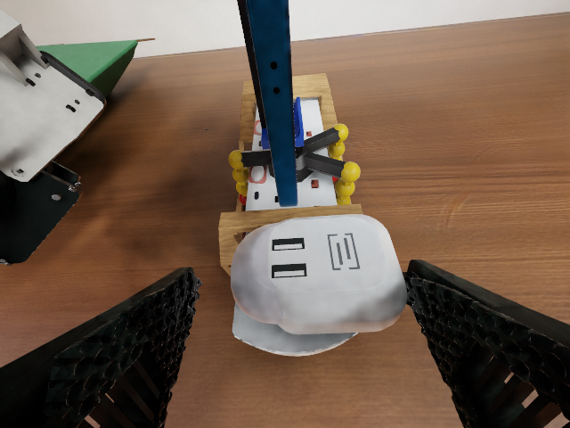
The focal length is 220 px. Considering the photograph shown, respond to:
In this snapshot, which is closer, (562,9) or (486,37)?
(486,37)

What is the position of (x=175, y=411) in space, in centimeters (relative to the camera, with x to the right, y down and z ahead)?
(-6.7, 12.1, 13.6)

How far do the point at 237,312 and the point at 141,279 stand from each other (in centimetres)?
12.6

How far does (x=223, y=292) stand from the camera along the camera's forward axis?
174 millimetres

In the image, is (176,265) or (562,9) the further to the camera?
(562,9)

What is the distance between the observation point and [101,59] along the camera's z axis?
28.4 centimetres

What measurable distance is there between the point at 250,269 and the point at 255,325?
3.5 centimetres

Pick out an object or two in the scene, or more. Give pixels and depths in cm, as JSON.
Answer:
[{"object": "white charger adapter", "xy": [320, 283], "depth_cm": 7.9}]

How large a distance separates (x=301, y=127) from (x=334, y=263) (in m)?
0.07

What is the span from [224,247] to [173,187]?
0.479 feet

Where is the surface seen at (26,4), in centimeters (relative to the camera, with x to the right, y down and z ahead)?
(-47.2, -38.3, 40.4)

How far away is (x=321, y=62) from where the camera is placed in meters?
0.39

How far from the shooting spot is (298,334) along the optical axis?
99mm

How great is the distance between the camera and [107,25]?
1.413 ft

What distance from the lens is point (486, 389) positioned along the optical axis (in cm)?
6.3

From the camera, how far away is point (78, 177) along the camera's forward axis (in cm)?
17.6

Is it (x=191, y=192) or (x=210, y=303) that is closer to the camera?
(x=210, y=303)

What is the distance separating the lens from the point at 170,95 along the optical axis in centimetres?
36.6
